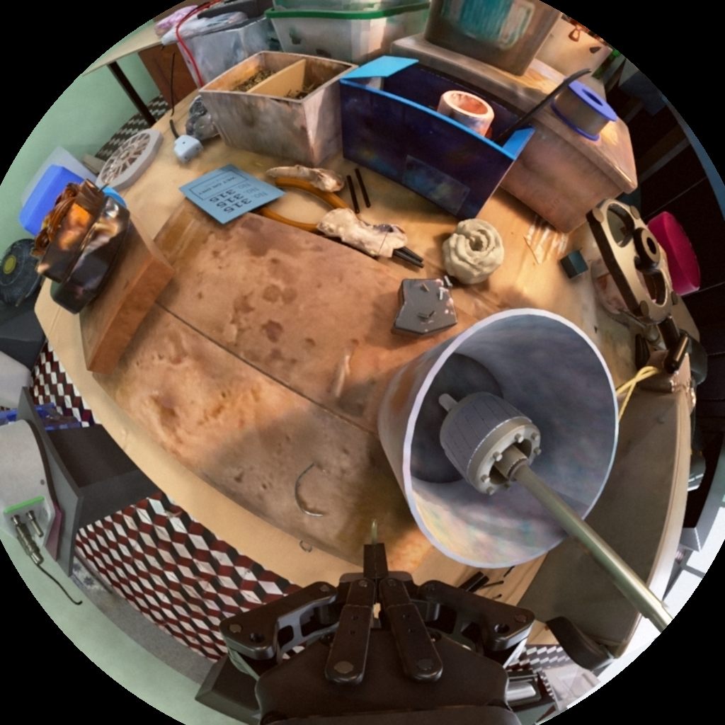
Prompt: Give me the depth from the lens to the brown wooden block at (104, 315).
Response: About 5.9 inches.

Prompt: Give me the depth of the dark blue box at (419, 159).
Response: About 7.3 inches.

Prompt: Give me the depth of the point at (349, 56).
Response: About 6.1 inches.

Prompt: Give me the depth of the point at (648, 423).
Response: About 4.0 inches.

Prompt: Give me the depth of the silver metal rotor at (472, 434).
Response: About 4.7 inches.

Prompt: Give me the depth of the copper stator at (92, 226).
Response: About 4.7 inches.

